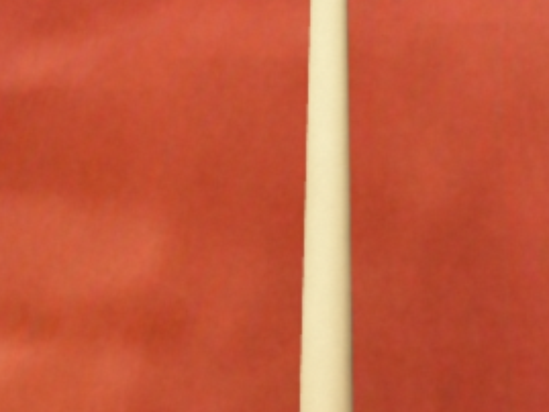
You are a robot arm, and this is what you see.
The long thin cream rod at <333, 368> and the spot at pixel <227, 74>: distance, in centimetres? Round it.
~13 cm.
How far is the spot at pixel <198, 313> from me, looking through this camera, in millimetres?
~200 mm.
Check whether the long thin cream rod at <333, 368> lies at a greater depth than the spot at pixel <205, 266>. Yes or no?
No.
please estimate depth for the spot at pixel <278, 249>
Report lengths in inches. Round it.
~8 in.
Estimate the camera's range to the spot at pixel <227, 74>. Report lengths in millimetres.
~232 mm.
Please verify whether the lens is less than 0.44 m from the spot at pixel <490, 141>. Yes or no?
Yes.
